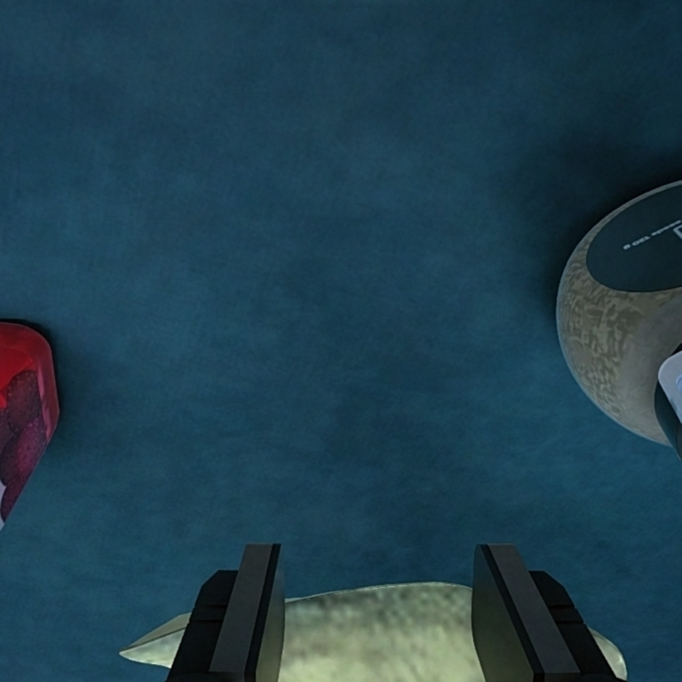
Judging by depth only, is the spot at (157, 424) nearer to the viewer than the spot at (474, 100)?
nope
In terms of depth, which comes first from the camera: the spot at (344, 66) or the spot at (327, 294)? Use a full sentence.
For the spot at (344, 66) versus the spot at (327, 294), closer to the camera is the spot at (344, 66).
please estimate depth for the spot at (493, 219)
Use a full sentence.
The spot at (493, 219) appears at a camera distance of 0.257 m.
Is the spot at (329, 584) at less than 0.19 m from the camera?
nope
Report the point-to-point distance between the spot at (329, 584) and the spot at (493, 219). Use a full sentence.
The actual distance between the spot at (329, 584) and the spot at (493, 219) is close to 0.238 m.
